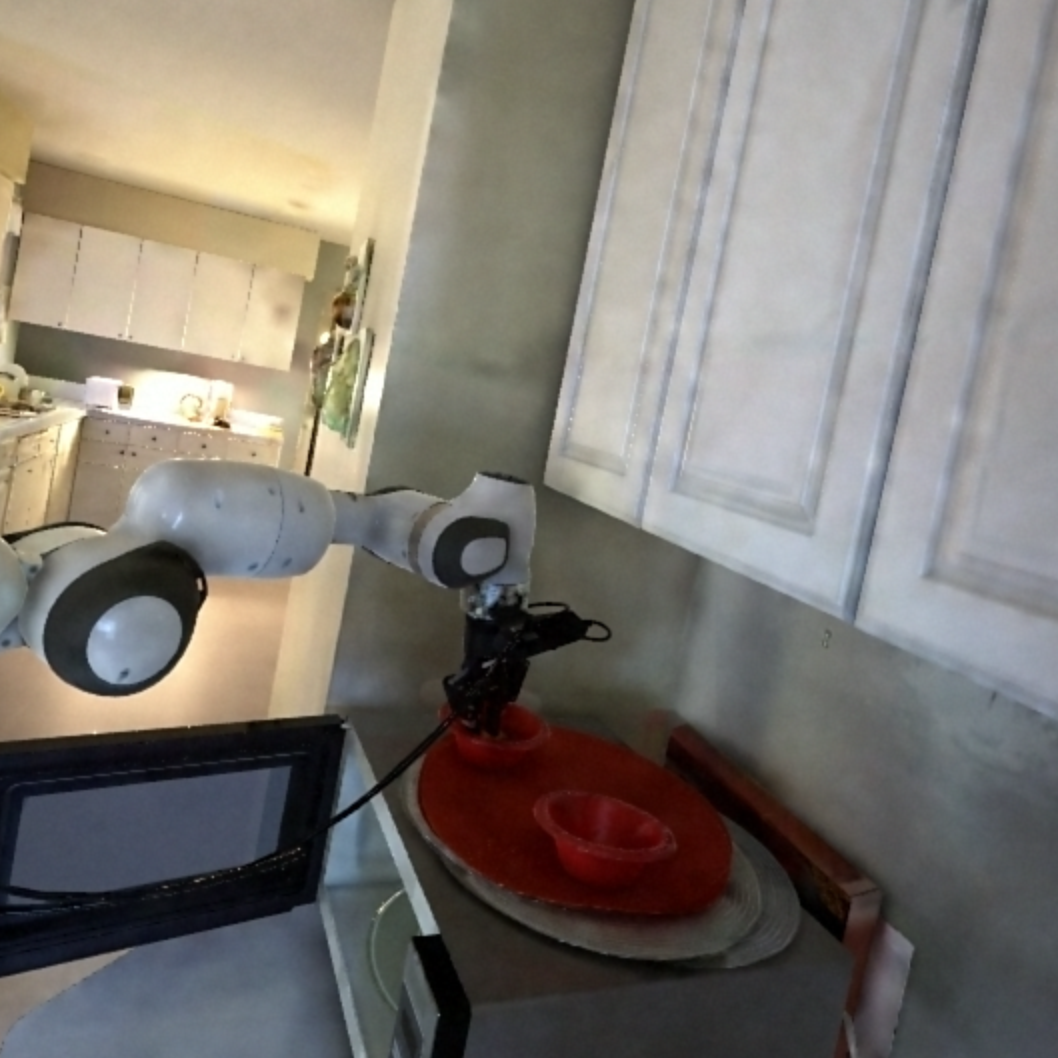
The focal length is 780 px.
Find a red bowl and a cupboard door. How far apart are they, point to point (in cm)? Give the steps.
Red bowl: pixel (609, 825), depth: about 87.8 cm
Cupboard door: pixel (751, 405), depth: about 72.4 cm
Gap in the image plane: about 47.7 cm
Depth gap = 87.8 - 72.4 = 15.4 cm
Distance = sqrt(gap in the image plane^2 + depth gap^2) = sqrt(47.7^2 + 15.4^2) = 50.1 cm
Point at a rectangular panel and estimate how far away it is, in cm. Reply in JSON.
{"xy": [881, 1003], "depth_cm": 85.9}
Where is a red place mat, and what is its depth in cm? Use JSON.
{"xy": [571, 735], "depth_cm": 116.2}
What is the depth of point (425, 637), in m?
1.214
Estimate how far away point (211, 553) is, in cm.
66.8
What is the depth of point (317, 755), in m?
1.106
